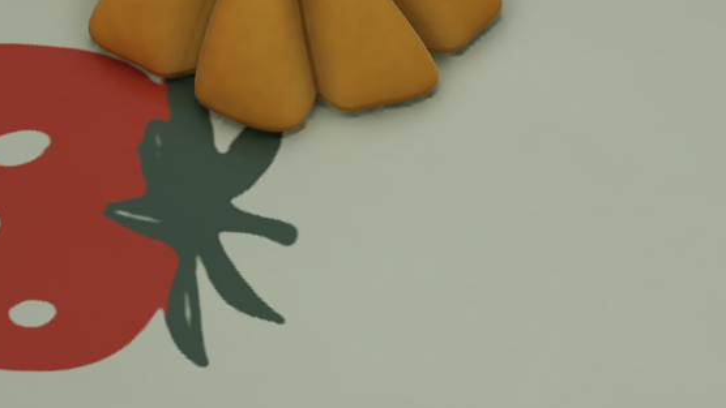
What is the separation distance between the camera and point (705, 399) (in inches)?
20.78

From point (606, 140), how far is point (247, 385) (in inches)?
2.12

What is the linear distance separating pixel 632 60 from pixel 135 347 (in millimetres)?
70

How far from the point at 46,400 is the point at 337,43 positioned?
5.5cm

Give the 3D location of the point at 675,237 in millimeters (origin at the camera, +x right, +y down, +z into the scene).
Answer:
(34, 4, 542)

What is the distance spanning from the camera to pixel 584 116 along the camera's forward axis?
553mm

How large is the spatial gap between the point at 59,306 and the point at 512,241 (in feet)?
0.165

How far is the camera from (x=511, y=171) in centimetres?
54.7

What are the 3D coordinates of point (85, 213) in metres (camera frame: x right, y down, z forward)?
(-0.030, 0.001, 0.540)

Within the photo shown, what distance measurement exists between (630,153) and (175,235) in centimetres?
5.2

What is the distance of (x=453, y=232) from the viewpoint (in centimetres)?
54.1

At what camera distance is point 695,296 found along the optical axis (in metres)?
0.537

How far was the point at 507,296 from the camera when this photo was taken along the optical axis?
1.757 feet

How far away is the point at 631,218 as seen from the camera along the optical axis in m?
0.544

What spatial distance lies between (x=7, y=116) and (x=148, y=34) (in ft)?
0.060

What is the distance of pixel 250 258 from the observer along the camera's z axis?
0.537 metres

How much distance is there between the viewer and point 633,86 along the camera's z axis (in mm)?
556

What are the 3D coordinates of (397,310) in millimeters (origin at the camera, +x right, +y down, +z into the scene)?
(4, 12, 533)
